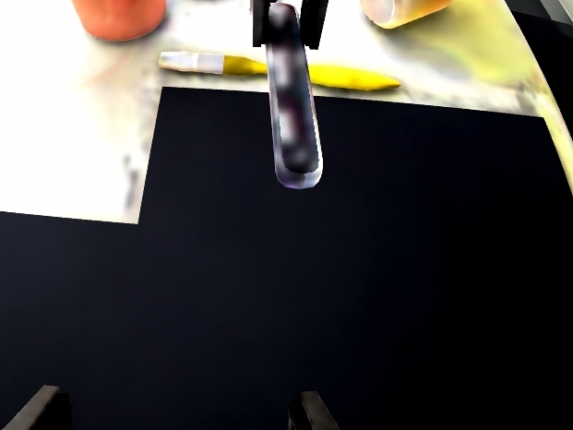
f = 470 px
point [252, 408] distance from viewpoint (cm) = 26.0
closer to viewer the yellow brush at [234, 62] vs point [101, 354] = point [101, 354]
point [228, 282] distance to camera (cm) = 29.4
point [111, 288] depth value (cm) = 28.0
point [509, 335] observed depth (cm) = 30.4
Euclidean the yellow brush at [234, 62]–point [252, 408] (cm) = 26.6
point [254, 98] z-depth (cm) = 36.8
distance from camera to point [176, 41] (cm) = 39.2
